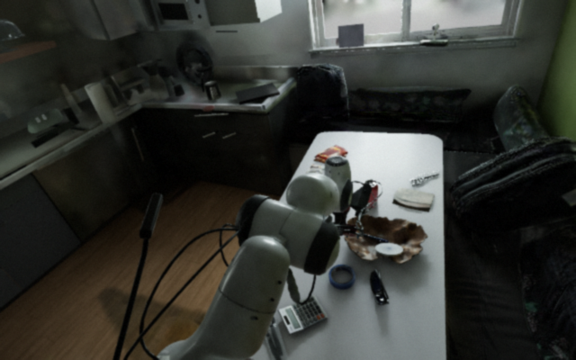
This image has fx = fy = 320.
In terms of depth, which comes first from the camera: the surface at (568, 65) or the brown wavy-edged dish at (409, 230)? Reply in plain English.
The brown wavy-edged dish at (409, 230) is the nearer one.
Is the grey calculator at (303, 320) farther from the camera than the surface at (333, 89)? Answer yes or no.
No
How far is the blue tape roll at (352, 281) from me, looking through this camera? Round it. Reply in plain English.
4 feet from the camera.
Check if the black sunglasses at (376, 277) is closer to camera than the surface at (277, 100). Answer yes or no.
Yes
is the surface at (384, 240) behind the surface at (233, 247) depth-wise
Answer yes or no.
No
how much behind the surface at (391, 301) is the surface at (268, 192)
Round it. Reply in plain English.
Just about 6 feet.
